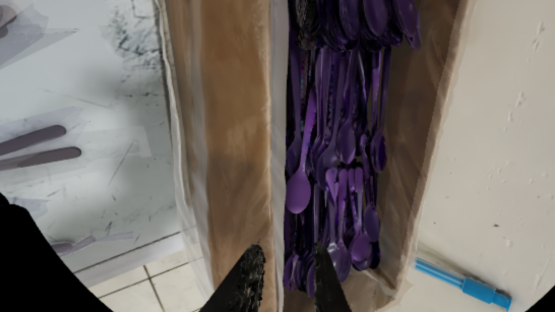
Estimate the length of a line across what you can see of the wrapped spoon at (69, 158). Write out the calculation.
True size ~ 3.2 cm
Edge pixels: (65, 138), (72, 170)
Size in the image = sqrt((72 - 65)**2 + (170 - 138)**2) = 33 px
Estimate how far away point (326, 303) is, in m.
0.078
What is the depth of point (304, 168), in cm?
32.4
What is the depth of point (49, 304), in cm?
1.3
